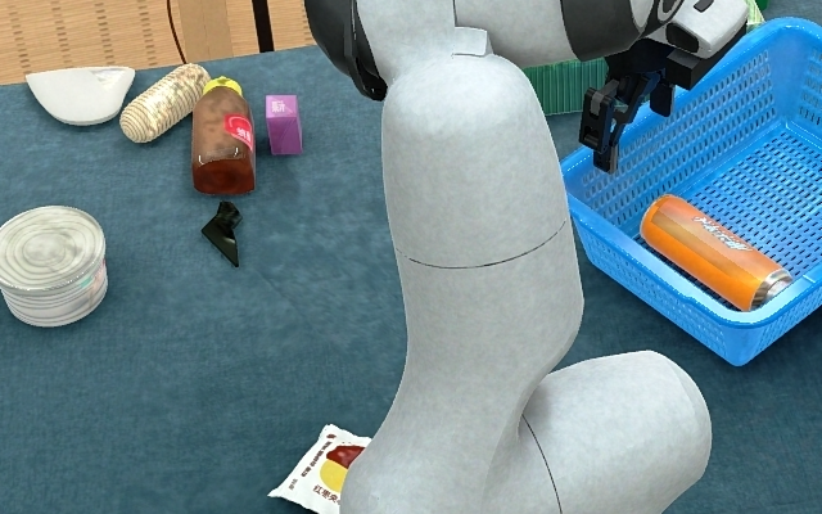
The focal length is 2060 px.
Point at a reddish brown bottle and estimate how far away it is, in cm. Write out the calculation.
Location: (233, 120)
Edges: (192, 140), (253, 140)
Span in the image = 253 - 192 = 61 px
Physical span: about 6.2 cm
Depth = focal length * physical span / span in the image = 2060 * 6.2 / 61 = 209.4 cm
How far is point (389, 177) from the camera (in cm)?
122.6
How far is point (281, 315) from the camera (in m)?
1.952
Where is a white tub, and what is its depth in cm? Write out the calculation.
Location: (26, 309)
Edges: (11, 311), (107, 285)
Span in the image = sqrt((107 - 11)^2 + (311 - 285)^2) = 99 px
Physical span: about 9.4 cm
Depth = focal length * physical span / span in the image = 2060 * 9.4 / 99 = 195.6 cm
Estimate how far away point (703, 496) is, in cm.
177.0
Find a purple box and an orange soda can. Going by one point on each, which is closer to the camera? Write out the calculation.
Purple box: at (283, 112), depth: about 207.4 cm
Orange soda can: at (759, 276), depth: about 186.7 cm
Depths: 186.7 < 207.4
Answer: orange soda can
